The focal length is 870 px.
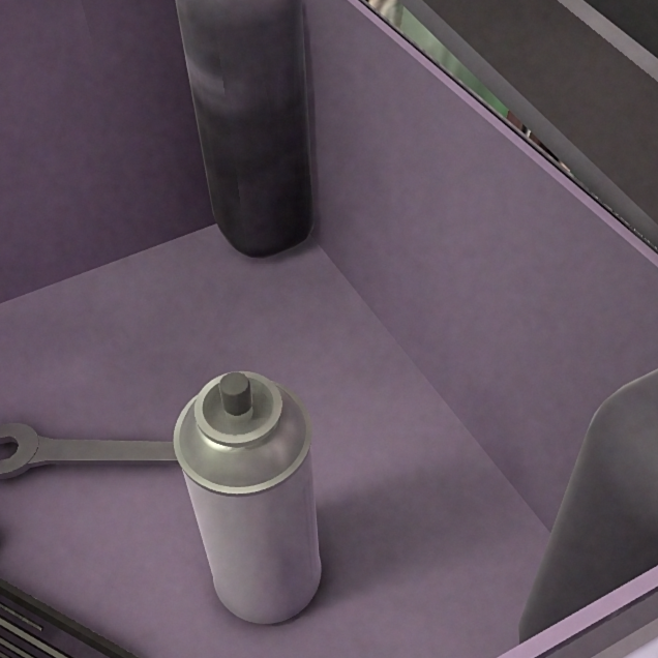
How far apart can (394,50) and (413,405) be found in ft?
0.64

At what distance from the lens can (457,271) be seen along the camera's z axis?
1.341 feet

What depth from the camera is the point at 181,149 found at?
0.53 m

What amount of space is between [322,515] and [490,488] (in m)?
0.09

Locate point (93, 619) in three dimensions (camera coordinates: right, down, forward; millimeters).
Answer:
(-111, 137, 409)

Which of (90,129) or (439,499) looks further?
(90,129)

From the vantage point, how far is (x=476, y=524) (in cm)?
43.7

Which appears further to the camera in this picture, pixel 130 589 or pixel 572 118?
pixel 130 589

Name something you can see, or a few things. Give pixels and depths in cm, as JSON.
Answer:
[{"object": "open end wrench", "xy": [102, 450], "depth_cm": 46.0}, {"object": "spray can", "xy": [247, 492], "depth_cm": 31.2}]

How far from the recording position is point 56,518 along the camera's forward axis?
1.455 ft

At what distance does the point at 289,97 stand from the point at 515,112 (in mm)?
172

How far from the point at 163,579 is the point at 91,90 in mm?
262

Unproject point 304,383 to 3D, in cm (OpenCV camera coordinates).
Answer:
(-1.4, 3.1, 49.6)

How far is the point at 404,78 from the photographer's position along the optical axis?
0.38m

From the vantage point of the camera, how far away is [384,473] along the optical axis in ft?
1.50

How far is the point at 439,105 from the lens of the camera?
363 mm

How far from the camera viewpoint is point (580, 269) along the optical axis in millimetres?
321
